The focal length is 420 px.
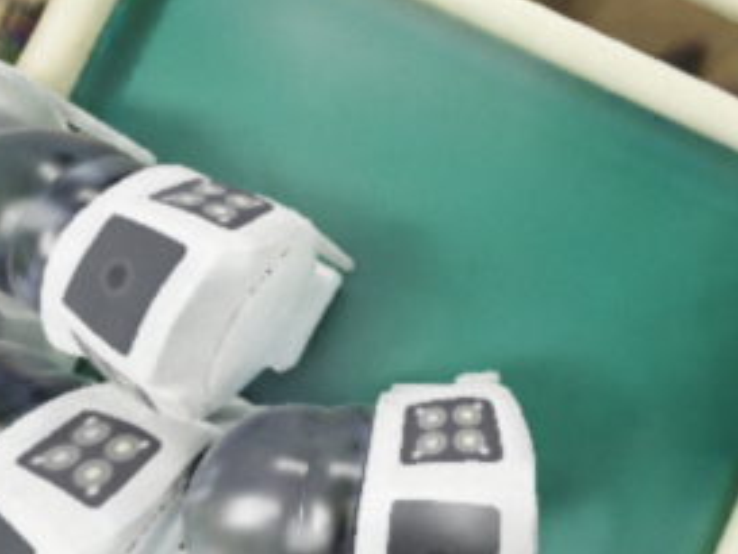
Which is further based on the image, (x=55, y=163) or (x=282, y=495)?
(x=55, y=163)

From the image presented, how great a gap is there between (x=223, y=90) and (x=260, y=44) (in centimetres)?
4.5

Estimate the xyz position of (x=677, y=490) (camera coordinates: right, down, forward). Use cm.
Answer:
(22.4, 15.4, 25.5)

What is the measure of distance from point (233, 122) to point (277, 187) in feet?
0.192

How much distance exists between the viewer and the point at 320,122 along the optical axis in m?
0.325

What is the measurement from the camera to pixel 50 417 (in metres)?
0.190

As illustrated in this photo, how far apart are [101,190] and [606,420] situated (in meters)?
0.317

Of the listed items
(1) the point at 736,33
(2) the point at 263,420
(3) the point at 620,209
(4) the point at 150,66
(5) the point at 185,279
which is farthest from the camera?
(1) the point at 736,33

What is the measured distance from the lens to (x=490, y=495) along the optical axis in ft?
0.435

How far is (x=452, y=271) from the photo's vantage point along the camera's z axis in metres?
0.298

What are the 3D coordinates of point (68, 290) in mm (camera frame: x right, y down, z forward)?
(-103, 6, 172)

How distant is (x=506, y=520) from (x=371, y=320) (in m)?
0.186

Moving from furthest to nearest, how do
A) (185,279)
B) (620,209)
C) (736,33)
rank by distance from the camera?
1. (736,33)
2. (620,209)
3. (185,279)

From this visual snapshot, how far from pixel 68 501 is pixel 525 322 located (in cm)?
25.6

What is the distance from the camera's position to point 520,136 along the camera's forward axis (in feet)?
0.986

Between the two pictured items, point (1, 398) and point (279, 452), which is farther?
point (1, 398)

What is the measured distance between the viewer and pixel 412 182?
0.310 metres

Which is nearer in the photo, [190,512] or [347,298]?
[190,512]

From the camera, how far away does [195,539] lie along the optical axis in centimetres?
16.7

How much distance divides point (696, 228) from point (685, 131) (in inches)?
2.94

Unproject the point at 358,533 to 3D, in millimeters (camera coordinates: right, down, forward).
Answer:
(-1, 92, 146)

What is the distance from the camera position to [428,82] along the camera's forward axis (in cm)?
31.6

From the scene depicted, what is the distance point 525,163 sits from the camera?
0.298m
